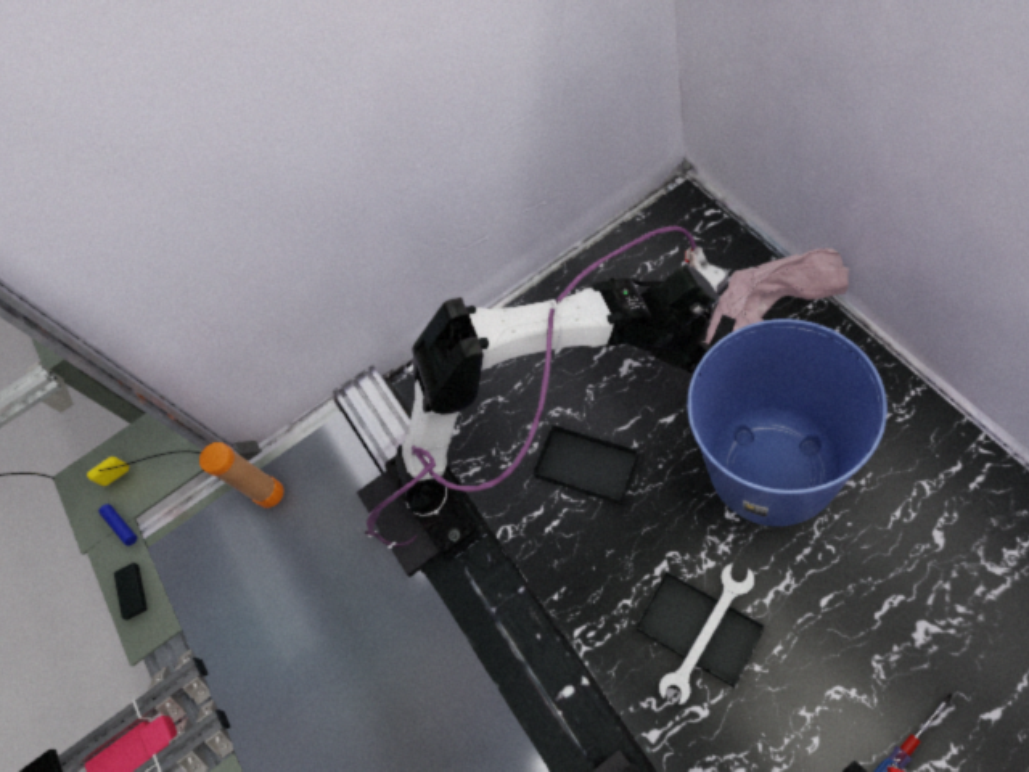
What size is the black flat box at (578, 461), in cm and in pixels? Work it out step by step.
Real span ~ 16.2 cm
Edge pixels: (541, 450), (631, 478)
Span in pixels = sqrt((631 - 541)**2 + (478 - 450)**2) = 94 px
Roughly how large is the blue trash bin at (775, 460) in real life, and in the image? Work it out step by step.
Real span ~ 26.5 cm
Edge pixels: (712, 483), (852, 342)
Span in pixels = sqrt((852 - 712)**2 + (483 - 342)**2) = 199 px
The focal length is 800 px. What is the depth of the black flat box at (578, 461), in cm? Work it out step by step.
Depth = focal length * real span / span in pixels = 800 * 16.2 / 94 = 137.9 cm
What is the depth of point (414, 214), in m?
1.309
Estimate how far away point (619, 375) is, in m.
1.391
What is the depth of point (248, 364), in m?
1.327
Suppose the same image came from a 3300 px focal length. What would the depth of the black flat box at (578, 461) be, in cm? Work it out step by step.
Depth = focal length * real span / span in pixels = 3300 * 16.2 / 94 = 568.7 cm
